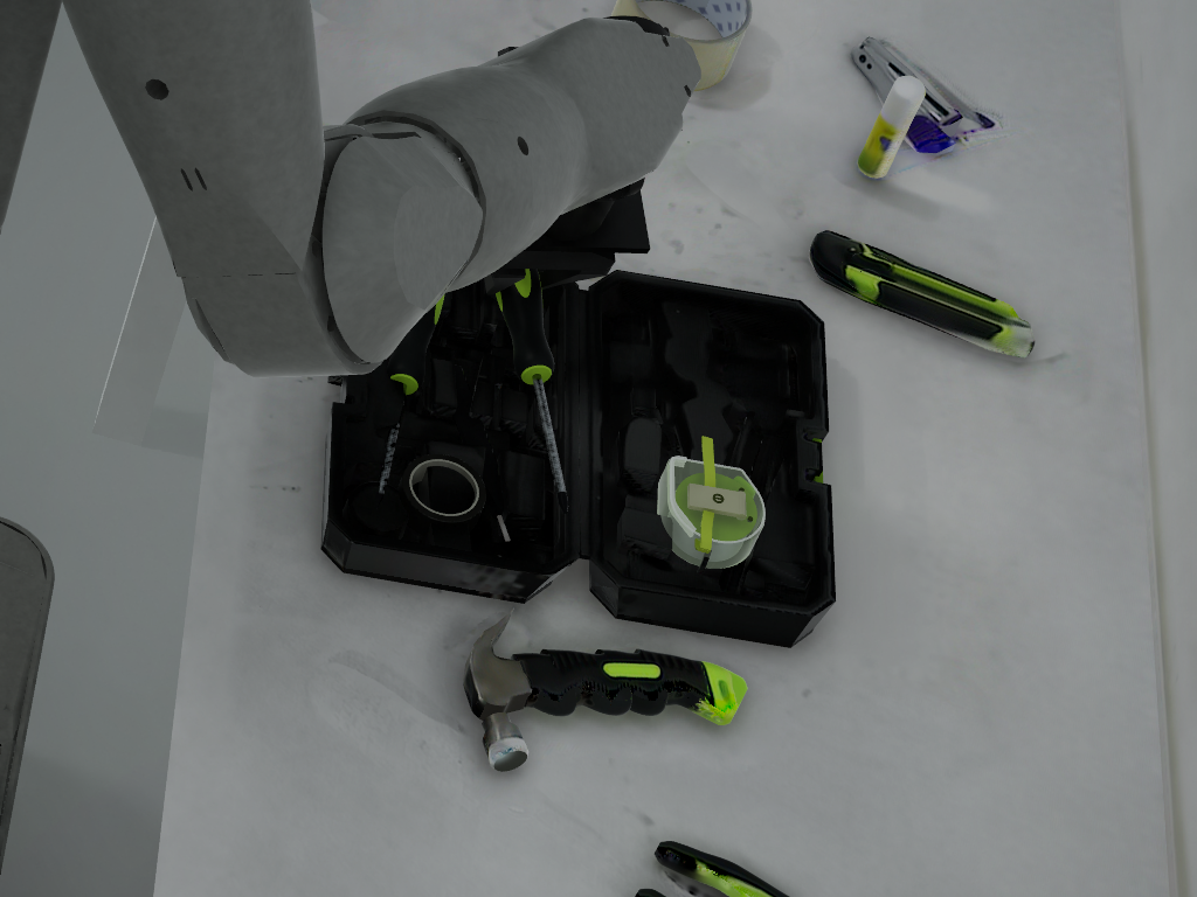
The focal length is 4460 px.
Q1. If I'm looking through this camera, how far away is the tape measure at column 710, row 492?
A) 90 cm
B) 129 cm
C) 185 cm
D) 265 cm
A1. D

Q2. Do you know how wide the black tape roll at column 416, row 522 is?
A) 1 cm
B) 5 cm
C) 3 cm
A2. B

Q3. What's the z-distance of the black tape roll at column 416, row 522 from the camera?
A) 698 cm
B) 260 cm
C) 426 cm
A3. B

